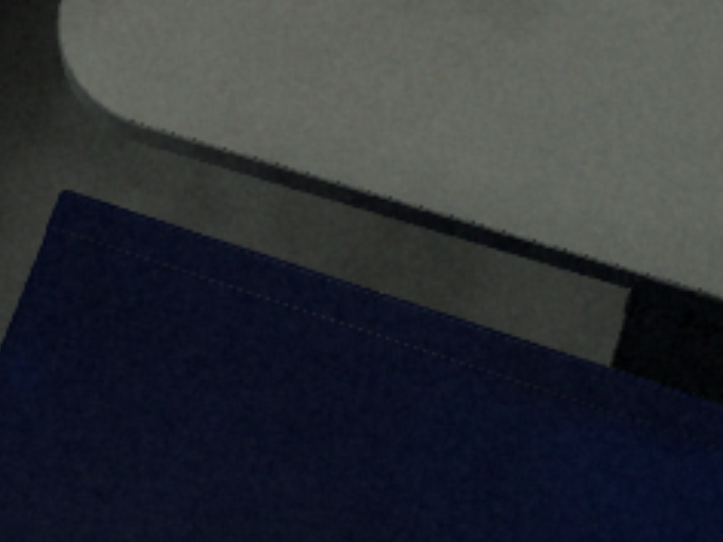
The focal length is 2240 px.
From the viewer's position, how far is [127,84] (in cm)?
77.8

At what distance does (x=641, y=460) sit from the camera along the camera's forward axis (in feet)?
1.94

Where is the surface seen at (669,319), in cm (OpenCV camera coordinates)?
(8.9, 1.4, 65.3)

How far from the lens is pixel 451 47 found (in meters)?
0.79

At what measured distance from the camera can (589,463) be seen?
59.1 cm

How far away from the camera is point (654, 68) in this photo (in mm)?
789

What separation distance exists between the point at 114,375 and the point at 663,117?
0.881 feet

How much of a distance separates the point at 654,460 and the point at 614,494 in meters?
0.01

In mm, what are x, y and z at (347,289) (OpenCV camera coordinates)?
(-4, 5, 603)

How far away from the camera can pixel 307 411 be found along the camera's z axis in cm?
59.2

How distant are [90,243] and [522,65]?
234 mm

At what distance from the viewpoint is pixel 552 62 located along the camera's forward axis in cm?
78.8

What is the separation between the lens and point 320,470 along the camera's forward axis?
0.59m

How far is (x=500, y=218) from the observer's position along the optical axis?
769mm

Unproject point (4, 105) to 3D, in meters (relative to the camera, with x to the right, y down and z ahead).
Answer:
(-0.246, -0.114, 1.529)
